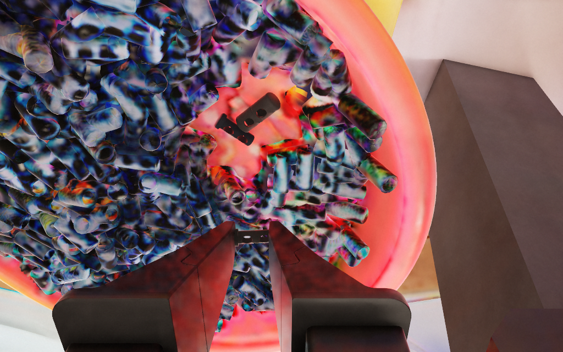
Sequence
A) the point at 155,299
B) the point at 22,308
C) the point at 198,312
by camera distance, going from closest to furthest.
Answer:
the point at 155,299, the point at 198,312, the point at 22,308

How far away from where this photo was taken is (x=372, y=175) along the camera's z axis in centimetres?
15.5

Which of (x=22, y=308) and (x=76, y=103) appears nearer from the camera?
(x=76, y=103)

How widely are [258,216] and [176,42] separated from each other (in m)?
0.092

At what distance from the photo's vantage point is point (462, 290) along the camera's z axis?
40.9cm

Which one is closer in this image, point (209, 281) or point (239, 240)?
point (209, 281)

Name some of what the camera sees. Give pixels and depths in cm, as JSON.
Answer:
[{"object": "black plastic cylinder", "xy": [238, 236], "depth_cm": 16.7}]

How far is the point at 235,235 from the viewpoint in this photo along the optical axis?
16.6 centimetres

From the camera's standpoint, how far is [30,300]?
1.118ft

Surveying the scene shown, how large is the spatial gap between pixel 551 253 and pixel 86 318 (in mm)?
352

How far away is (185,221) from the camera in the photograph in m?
0.189

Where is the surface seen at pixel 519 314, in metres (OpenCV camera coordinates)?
(0.053, 0.031, 0.091)

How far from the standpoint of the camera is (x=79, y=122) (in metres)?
0.147

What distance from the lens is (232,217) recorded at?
7.92 inches

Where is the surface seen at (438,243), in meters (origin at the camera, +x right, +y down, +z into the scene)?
(0.188, 0.081, 0.492)

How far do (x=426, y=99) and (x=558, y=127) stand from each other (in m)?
0.201

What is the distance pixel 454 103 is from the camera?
538 millimetres

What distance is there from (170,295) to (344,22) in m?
0.086
